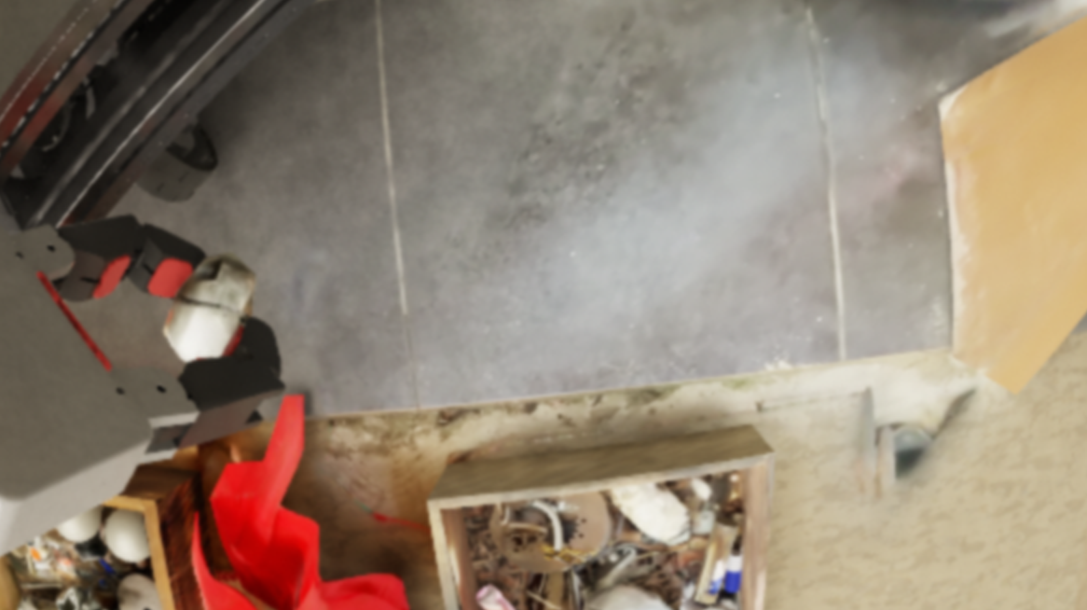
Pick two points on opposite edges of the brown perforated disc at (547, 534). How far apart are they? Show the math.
Actual span ≈ 11.9 cm
Opposite edges: (494, 541), (612, 526)
Span in the image = sqrt((612 - 494)^2 + (541 - 526)^2) = 119 px
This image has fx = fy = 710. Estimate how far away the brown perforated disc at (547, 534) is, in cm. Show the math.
Depth = focal length * actual span / span in the image = 710 * 11.9 / 119 = 71.0 cm
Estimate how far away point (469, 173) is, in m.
0.659
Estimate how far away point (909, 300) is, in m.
0.680
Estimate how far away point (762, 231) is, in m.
0.670
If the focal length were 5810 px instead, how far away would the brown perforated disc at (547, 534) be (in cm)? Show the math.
Depth = focal length * actual span / span in the image = 5810 * 11.9 / 119 = 581.0 cm
